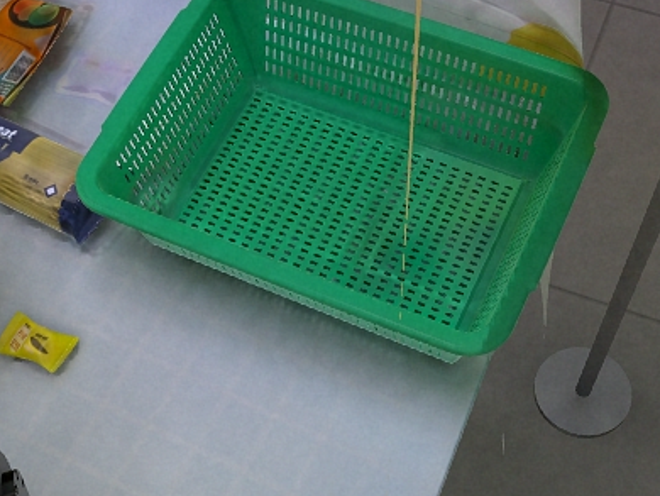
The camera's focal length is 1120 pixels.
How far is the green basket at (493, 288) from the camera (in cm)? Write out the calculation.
Physical size ≈ 35.2 cm
Edge pixels: (142, 66), (559, 233)
Apparent size = sqrt((559 - 142)^2 + (233 - 66)^2) = 449 px
Depth = focal length * physical size / apparent size = 1120 * 35.2 / 449 = 87.8 cm
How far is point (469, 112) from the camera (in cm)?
93.5
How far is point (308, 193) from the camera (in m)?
0.958
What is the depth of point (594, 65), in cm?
195.2
